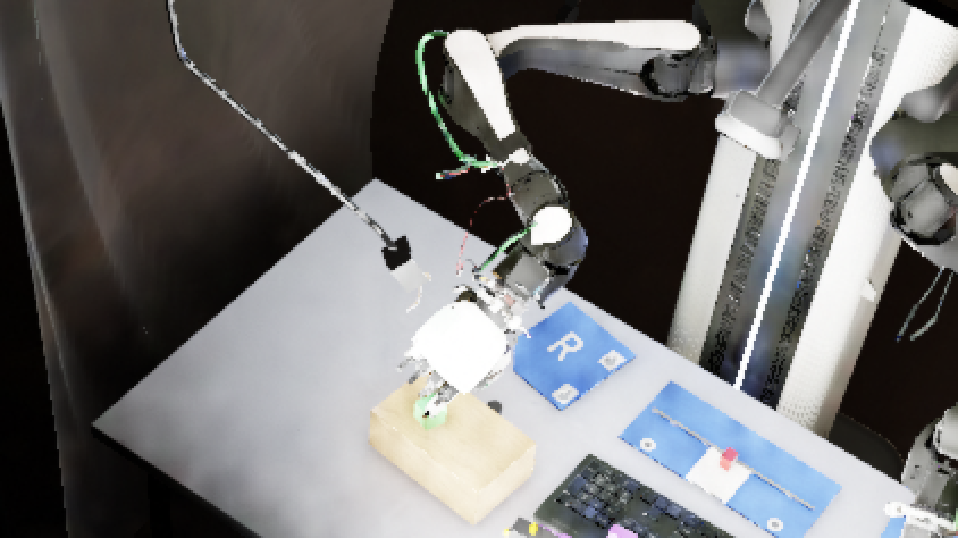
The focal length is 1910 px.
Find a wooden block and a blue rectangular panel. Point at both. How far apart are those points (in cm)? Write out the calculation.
Wooden block: at (468, 482), depth ≈ 237.4 cm
Blue rectangular panel: at (700, 425), depth ≈ 257.2 cm
Gap in the image plane ≈ 30.3 cm
Depth gap = 257.2 − 237.4 = 19.8 cm
Total distance = √(gap in the image plane² + depth gap²) = √(30.3² + 19.8²) = 36.2 cm
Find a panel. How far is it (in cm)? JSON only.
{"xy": [575, 366], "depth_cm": 260.8}
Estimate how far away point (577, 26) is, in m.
2.421
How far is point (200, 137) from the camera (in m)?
2.747
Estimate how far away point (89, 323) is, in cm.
271.5
